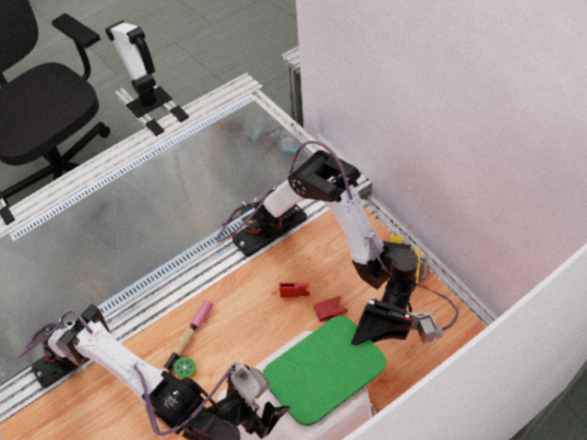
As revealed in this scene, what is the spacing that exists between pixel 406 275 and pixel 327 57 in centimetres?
62.8

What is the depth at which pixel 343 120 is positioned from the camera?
71.94 inches

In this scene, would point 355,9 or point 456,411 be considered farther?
point 355,9

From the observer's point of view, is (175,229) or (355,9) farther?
(175,229)

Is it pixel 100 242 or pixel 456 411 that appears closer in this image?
pixel 456 411

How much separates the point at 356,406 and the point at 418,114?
65.9 cm

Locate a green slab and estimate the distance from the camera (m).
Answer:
[321,379], 1.346 m

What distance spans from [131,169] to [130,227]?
0.212 metres

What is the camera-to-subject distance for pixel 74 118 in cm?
251.8

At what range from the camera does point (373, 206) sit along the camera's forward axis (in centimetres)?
189.9

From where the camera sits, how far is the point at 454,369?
58.8cm

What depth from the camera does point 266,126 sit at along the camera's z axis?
2.023 m

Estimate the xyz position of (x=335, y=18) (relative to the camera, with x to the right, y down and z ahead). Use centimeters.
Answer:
(10.3, -48.2, 158.0)

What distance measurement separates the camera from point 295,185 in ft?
4.734

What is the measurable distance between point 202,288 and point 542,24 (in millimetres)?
1035

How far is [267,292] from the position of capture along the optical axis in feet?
5.527

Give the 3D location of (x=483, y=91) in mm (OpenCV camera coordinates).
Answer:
(371, -254, 1283)

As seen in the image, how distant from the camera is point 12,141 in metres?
2.469
